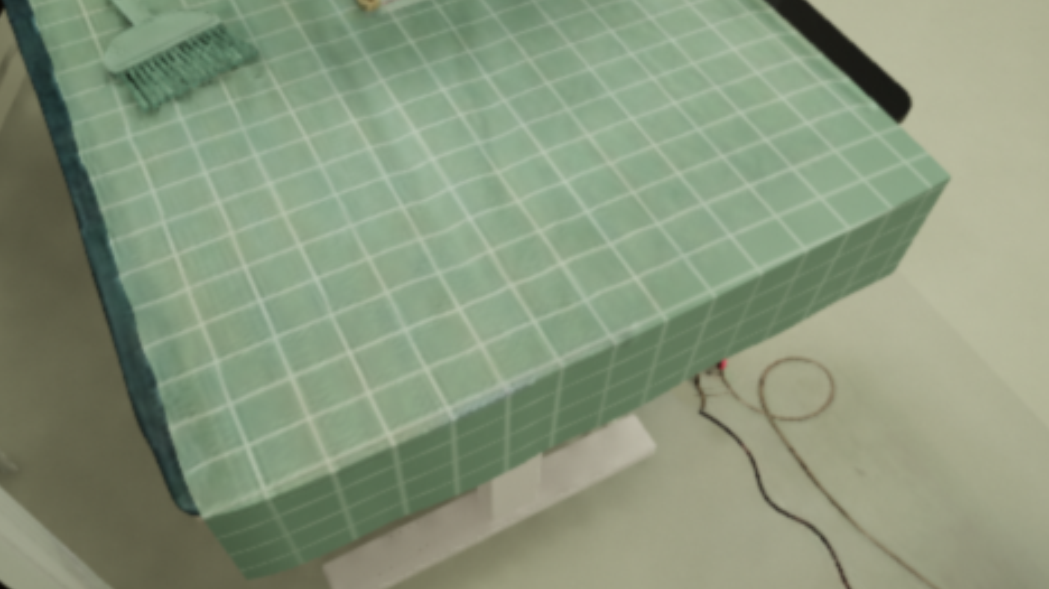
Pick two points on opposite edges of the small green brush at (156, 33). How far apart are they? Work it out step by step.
Physical size: about 11.9 cm
Endpoints: (103, 62), (204, 9)
Size in pixels = sqrt((204 - 103)^2 + (62 - 9)^2) = 114 px
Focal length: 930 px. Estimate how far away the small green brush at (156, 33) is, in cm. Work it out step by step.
Depth = focal length * physical size / size in pixels = 930 * 11.9 / 114 = 97.1 cm
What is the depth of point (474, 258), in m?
0.794
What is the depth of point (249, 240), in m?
0.805
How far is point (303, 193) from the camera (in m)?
0.835
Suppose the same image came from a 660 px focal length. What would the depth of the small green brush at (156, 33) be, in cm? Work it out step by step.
Depth = focal length * physical size / size in pixels = 660 * 11.9 / 114 = 68.9 cm
